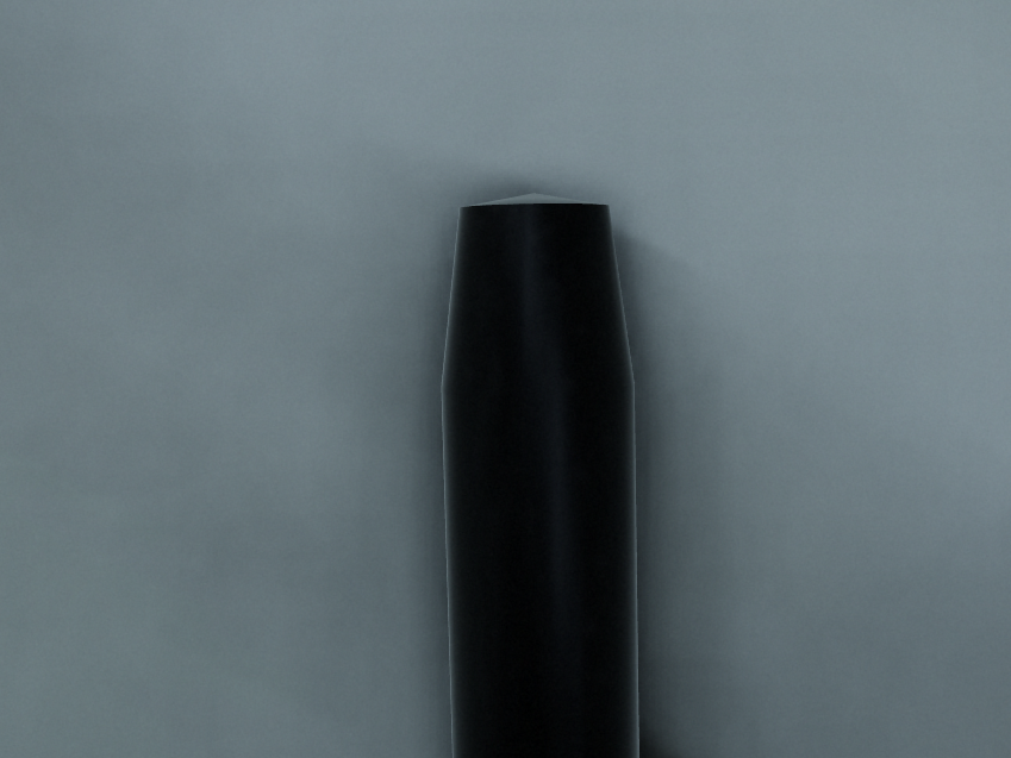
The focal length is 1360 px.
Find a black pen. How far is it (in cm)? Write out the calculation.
Pixel: (524, 702)
Edges: (448, 600), (637, 596)
Span in pixels = √((637 − 448)² + (600 − 596)²) = 189 px
True span ≈ 1.3 cm
Depth = focal length × true span / span in pixels = 1360 × 1.3 / 189 = 9.4 cm
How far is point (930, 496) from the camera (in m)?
0.106
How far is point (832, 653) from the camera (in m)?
0.108
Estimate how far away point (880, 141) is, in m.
0.103
